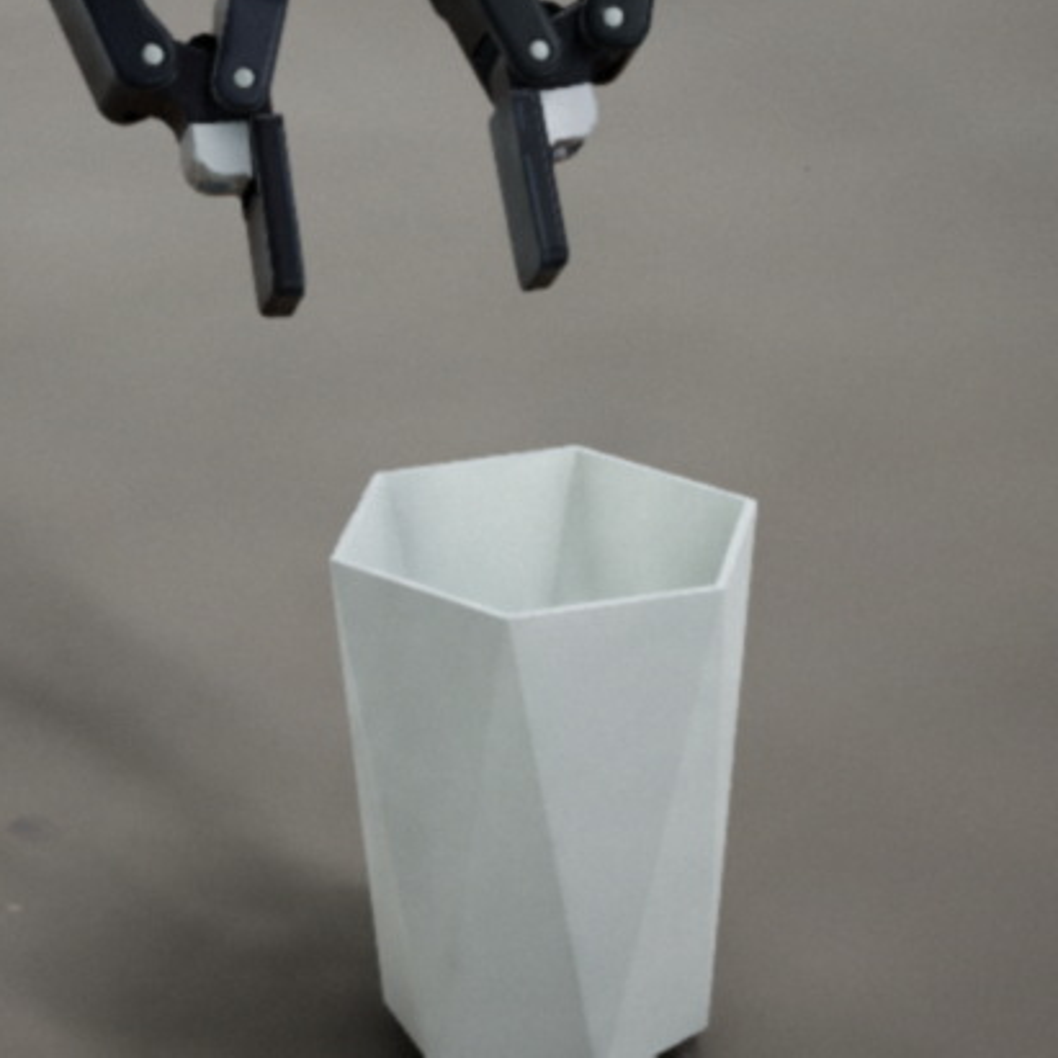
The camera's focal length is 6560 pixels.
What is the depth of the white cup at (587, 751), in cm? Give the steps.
Real size: about 7.3 cm
Edges: (352, 751), (733, 751)
Size in the image = 733 - 352 = 381 px
Distance = focal length * real size / size in the image = 6560 * 7.3 / 381 = 125.7 cm
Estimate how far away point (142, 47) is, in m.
1.32
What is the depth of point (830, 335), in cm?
166.6
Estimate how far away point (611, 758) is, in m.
1.24
